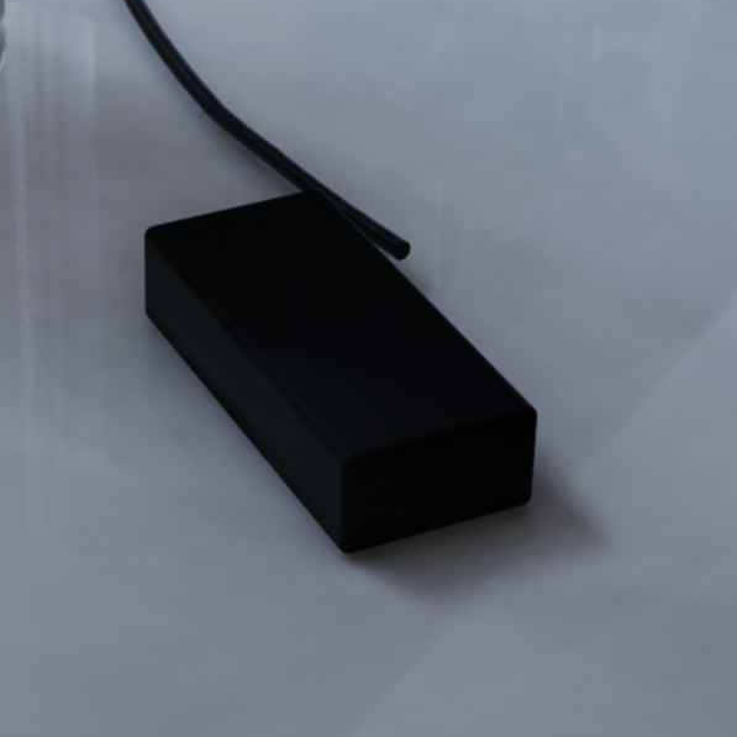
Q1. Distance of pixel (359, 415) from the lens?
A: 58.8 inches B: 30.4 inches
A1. B

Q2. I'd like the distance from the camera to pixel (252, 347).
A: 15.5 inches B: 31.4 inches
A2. B

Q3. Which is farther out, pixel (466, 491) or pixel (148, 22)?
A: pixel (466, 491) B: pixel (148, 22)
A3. B

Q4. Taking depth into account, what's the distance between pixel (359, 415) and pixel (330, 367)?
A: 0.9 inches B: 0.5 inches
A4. A

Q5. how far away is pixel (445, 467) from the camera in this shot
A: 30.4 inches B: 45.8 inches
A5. A

